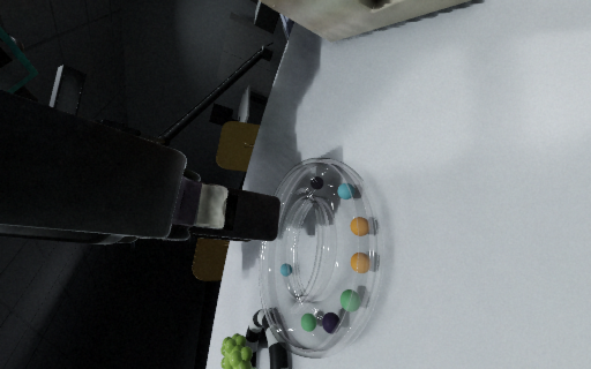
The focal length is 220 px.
The distance between the lens and the green ring @ (242,354) is 12cm.
From the look of it, pixel (388,359) is 7cm from the camera.
Comparing the clear ring @ (358,276) with pixel (383,163), the object at greater depth is pixel (383,163).
Pixel (515,77) lies at roughly 5cm from the camera.
